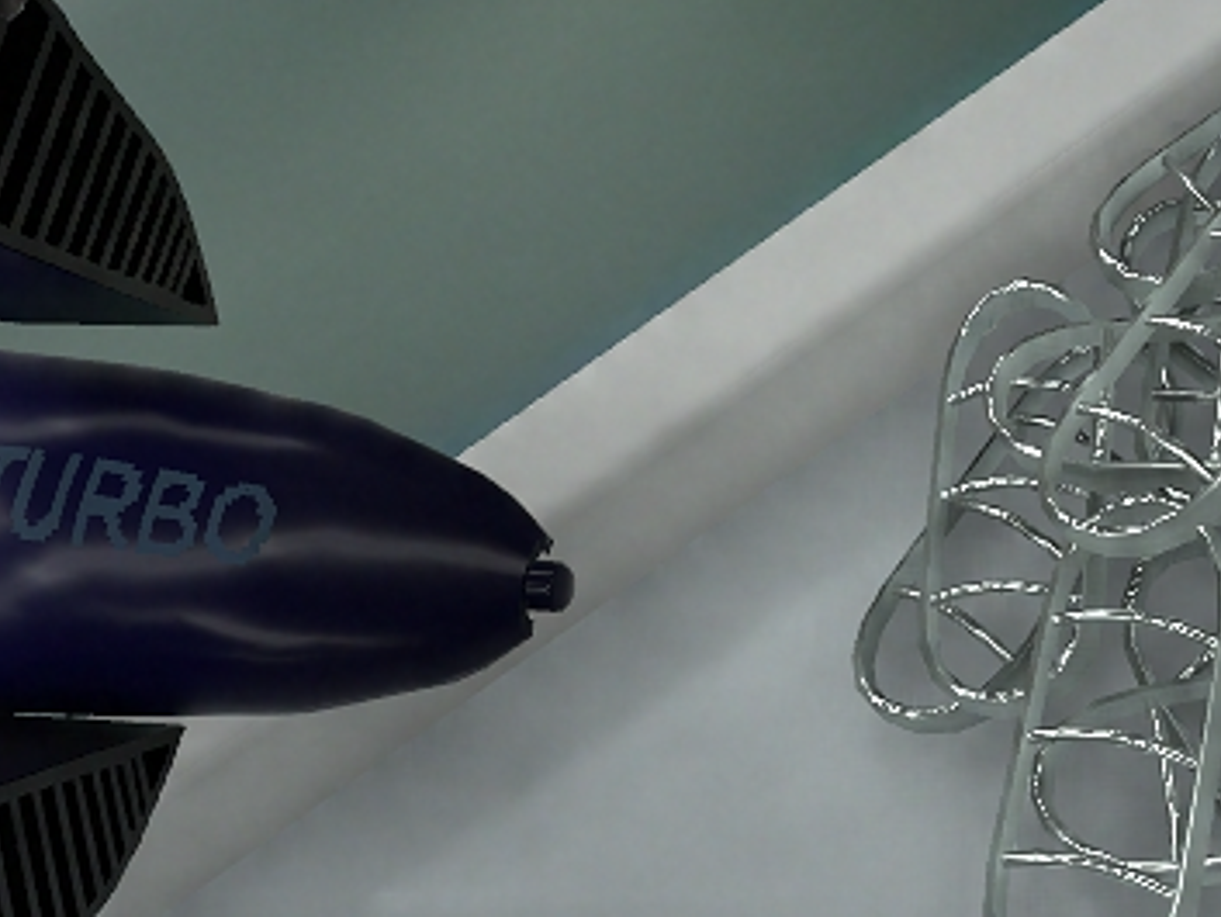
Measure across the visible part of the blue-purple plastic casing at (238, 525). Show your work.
Actual span ≈ 3.3 cm
Edge pixels: (238, 384), (238, 715)
Apparent span = 715 - 384 = 331 px
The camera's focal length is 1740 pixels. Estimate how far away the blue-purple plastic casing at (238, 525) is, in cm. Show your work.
Distance from the camera = focal length * actual span / apparent span = 1740 * 3.3 / 331 = 17.3 cm
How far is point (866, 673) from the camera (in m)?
0.200
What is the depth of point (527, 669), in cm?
22.4
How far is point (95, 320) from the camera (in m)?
0.179
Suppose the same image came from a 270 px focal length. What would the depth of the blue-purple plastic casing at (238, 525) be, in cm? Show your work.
Distance from the camera = focal length * actual span / apparent span = 270 * 3.3 / 331 = 2.7 cm
